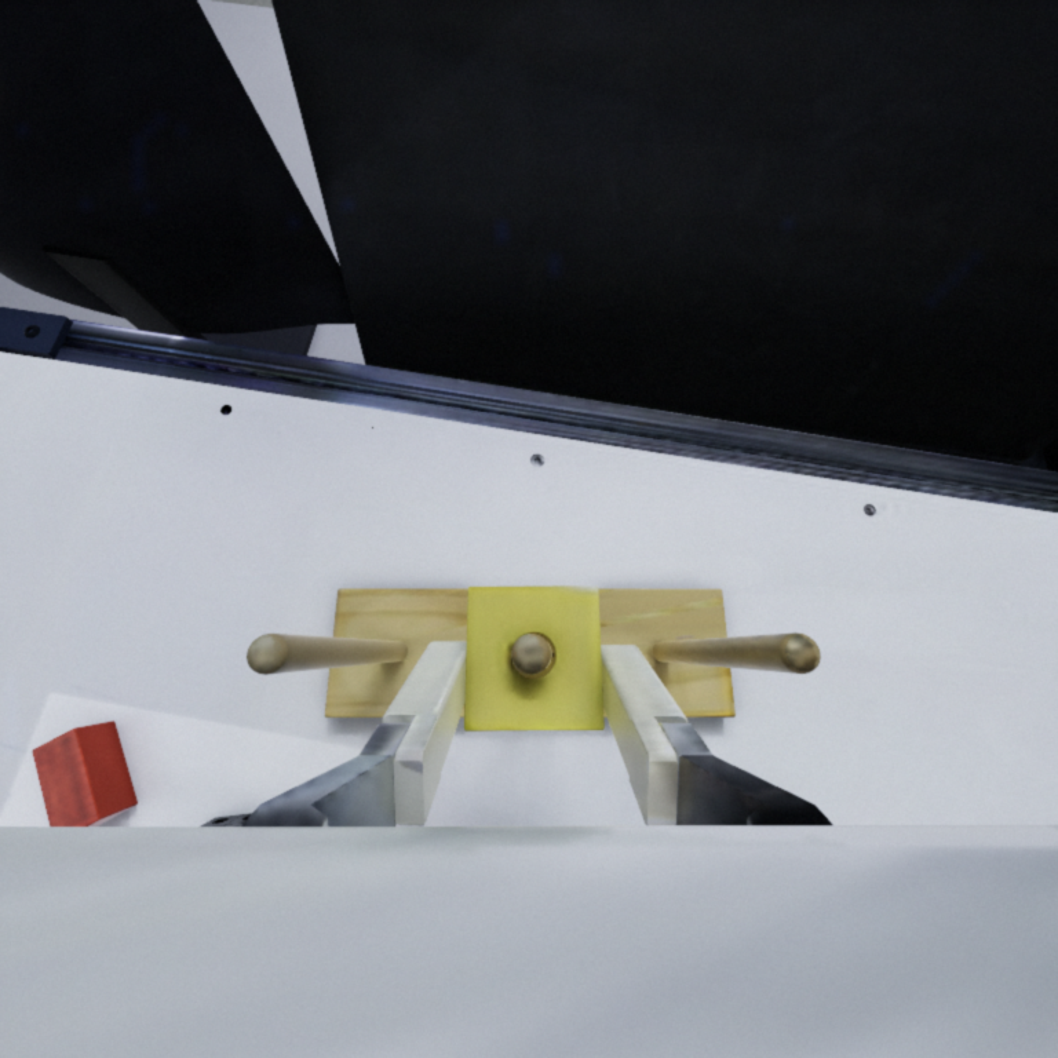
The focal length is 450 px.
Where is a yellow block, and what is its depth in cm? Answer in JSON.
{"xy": [520, 612], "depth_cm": 16.9}
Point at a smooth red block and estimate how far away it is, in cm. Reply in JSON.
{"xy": [95, 787], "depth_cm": 28.5}
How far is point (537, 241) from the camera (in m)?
0.41
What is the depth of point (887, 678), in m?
0.33
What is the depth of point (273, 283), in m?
0.49
